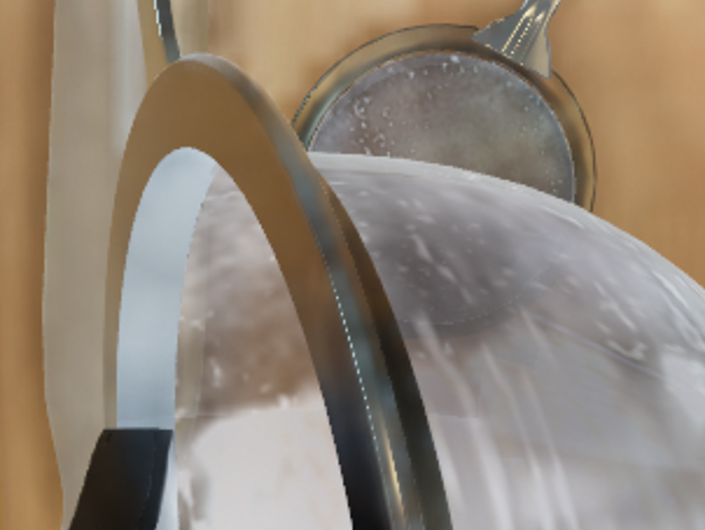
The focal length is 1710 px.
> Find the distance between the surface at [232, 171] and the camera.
It's 5.3 in away.
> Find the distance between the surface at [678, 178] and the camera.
It's 16.4 in away.
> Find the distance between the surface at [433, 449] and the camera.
It's 4.5 in away.
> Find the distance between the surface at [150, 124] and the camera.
It's 6.3 in away.
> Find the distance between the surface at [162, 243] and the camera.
It's 6.9 in away.
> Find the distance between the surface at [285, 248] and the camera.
It's 4.8 in away.
